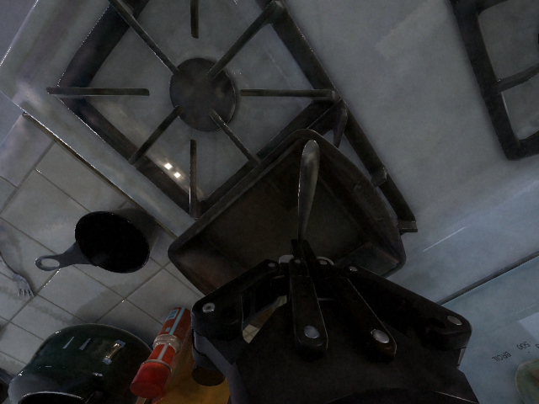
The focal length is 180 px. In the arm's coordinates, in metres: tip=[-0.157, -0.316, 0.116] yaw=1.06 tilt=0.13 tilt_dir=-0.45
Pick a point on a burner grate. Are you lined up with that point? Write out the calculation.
Burner grate: pixel (472, 40)
Where the gripper would land: (289, 213)
Error right in the image ≈ 0.188 m
Error up in the image ≈ 0.212 m
Image right, in the arm's axes = (cos(yaw), sin(yaw)) = (cos(1.06), sin(1.06)) = (0.489, 0.872)
Image up, in the arm's axes = (-sin(yaw), cos(yaw)) = (-0.872, 0.489)
Move = error right · image right + error up · image up = 0.188 · (0.489, 0.872) + 0.212 · (-0.872, 0.489) = (-0.093, 0.268) m
New position = tip + move = (-0.157, -0.316) + (-0.093, 0.268) = (-0.250, -0.048) m
Distance to move = √((-0.093)² + 0.268²) = 0.284 m
Lined up (within 0.02 m)? 0.284 ≥ 0.02, so no
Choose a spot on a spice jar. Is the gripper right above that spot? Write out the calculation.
Spice jar: pixel (170, 340)
Where the gripper would land: (289, 213)
Error right in the image ≈ -0.171 m
Error up in the image ≈ -0.216 m
Image right, in the arm's axes = (cos(yaw), sin(yaw)) = (cos(1.06), sin(1.06)) = (0.489, 0.872)
Image up, in the arm's axes = (-sin(yaw), cos(yaw)) = (-0.872, 0.489)
Move = error right · image right + error up · image up = -0.171 · (0.489, 0.872) + (-0.216) · (-0.872, 0.489) = (0.105, -0.255) m
New position = tip + move = (-0.157, -0.316) + (0.105, -0.255) = (-0.052, -0.571) m
Distance to move = √(0.105² + (-0.255)²) = 0.276 m
Lined up (within 0.02 m)? 0.276 ≥ 0.02, so no
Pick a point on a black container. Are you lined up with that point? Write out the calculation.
Black container: pixel (104, 230)
Where the gripper would land: (289, 213)
Error right in the image ≈ -0.268 m
Error up in the image ≈ -0.047 m
Image right, in the arm's axes = (cos(yaw), sin(yaw)) = (cos(1.06), sin(1.06)) = (0.489, 0.872)
Image up, in the arm's axes = (-sin(yaw), cos(yaw)) = (-0.872, 0.489)
Move = error right · image right + error up · image up = -0.268 · (0.489, 0.872) + (-0.047) · (-0.872, 0.489) = (-0.090, -0.257) m
New position = tip + move = (-0.157, -0.316) + (-0.090, -0.257) = (-0.247, -0.573) m
Distance to move = √((-0.090)² + (-0.257)²) = 0.272 m
Lined up (within 0.02 m)? 0.272 ≥ 0.02, so no
